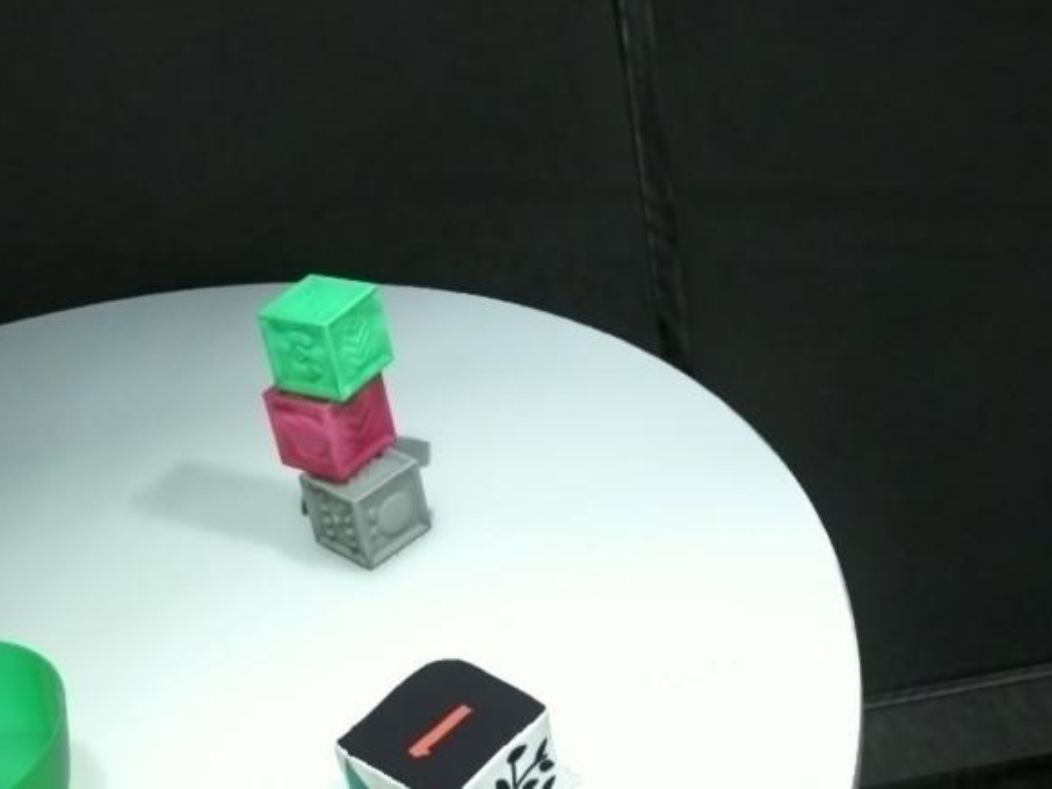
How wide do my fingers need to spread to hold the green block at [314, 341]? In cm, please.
Just about 7.4cm.
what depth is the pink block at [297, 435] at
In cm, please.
Maybe 99.4cm.
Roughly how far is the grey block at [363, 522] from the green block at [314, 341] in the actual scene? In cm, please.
That's roughly 11.5cm.
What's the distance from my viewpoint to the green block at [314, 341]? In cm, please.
95.6cm, roughly.
